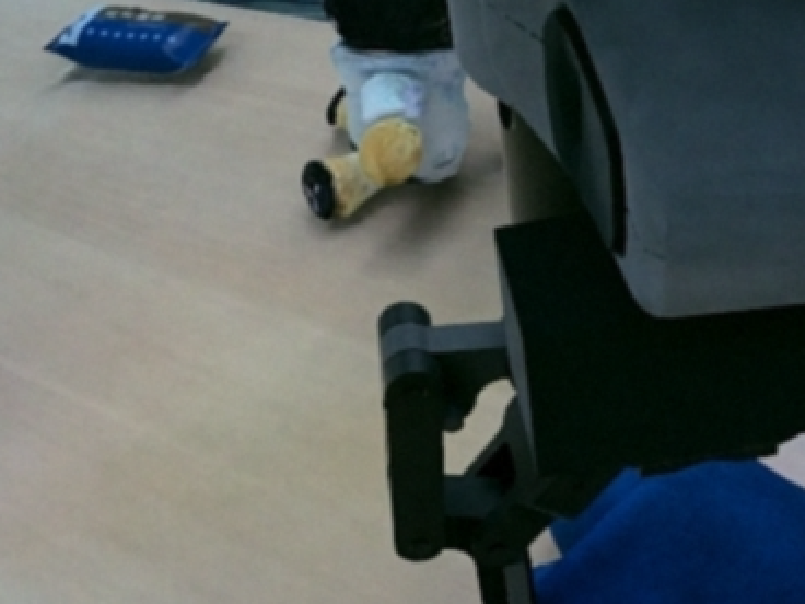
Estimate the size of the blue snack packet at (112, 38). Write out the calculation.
True size ≈ 11.2 cm
Endpoints: (56, 36), (212, 44)
Apparent size = √((212 − 56)² + (44 − 36)²) = 156 px
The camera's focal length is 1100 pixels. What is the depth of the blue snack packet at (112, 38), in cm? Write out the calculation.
Depth = focal length × true size / apparent size = 1100 × 11.2 / 156 = 79.0 cm
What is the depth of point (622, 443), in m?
0.148
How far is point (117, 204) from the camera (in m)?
0.642
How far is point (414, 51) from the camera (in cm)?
53.4
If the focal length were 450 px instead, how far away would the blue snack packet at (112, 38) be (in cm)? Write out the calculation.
Depth = focal length × true size / apparent size = 450 × 11.2 / 156 = 32.3 cm
